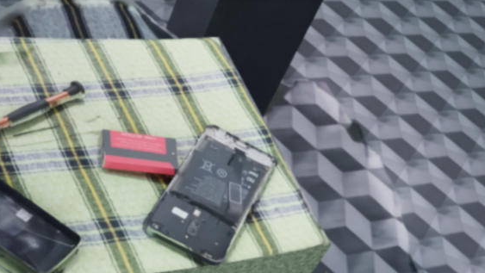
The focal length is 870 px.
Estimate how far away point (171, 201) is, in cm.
77.4
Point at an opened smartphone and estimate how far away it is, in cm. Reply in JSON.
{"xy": [210, 197], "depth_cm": 79.0}
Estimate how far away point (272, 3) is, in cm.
114.0
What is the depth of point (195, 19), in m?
1.197
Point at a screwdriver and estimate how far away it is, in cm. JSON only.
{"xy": [30, 109], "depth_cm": 78.2}
